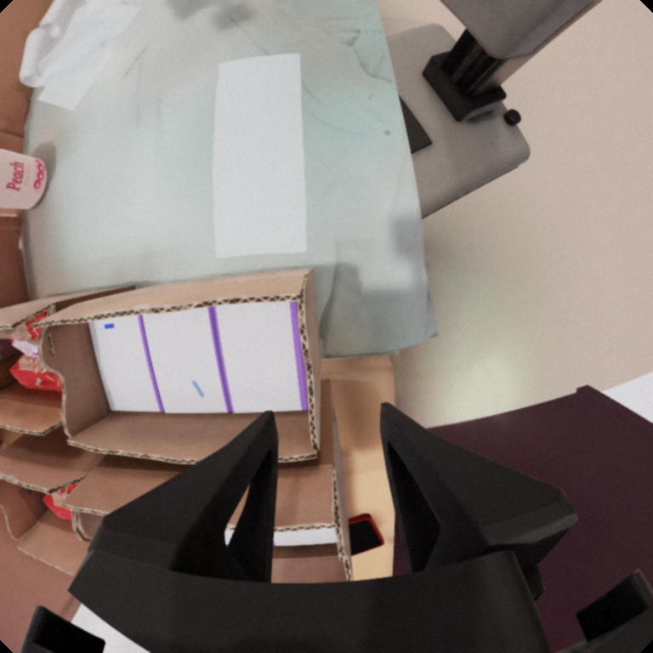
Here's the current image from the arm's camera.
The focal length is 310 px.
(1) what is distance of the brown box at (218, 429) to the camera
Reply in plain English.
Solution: The camera sees the brown box at (218, 429) at a depth of 21.1 cm.
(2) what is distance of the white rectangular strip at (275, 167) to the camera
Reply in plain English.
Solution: The camera sees the white rectangular strip at (275, 167) at a depth of 31.2 cm.
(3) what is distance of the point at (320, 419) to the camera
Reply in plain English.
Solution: The camera sees the point at (320, 419) at a depth of 24.4 cm.
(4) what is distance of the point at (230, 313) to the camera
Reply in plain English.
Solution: The camera sees the point at (230, 313) at a depth of 21.4 cm.
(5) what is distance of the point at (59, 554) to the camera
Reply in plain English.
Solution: The camera sees the point at (59, 554) at a depth of 18.7 cm.
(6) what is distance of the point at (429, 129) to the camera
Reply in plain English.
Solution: The camera sees the point at (429, 129) at a depth of 58.8 cm.
